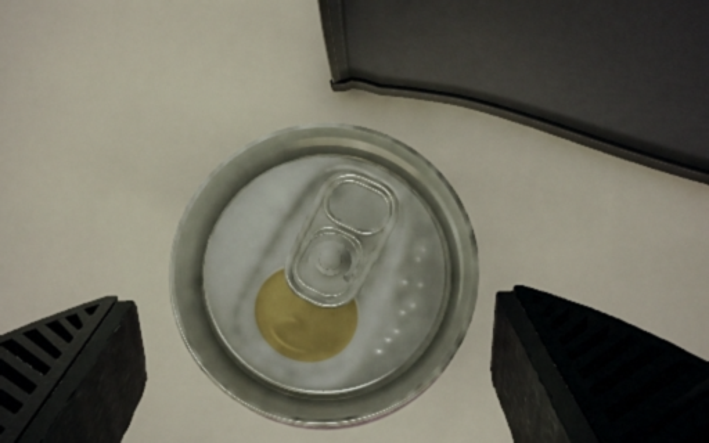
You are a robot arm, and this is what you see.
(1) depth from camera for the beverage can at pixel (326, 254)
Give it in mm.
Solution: It's roughly 104 millimetres from the lens.
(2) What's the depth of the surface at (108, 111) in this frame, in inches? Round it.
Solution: About 11 inches from the camera.
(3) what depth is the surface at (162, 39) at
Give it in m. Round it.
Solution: Roughly 0.29 metres.
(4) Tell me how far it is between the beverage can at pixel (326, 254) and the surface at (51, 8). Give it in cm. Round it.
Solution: Around 27 centimetres.
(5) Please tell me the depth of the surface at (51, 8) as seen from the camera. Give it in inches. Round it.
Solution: It's 12 inches away.
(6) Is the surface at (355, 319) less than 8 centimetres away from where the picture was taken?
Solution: Nope
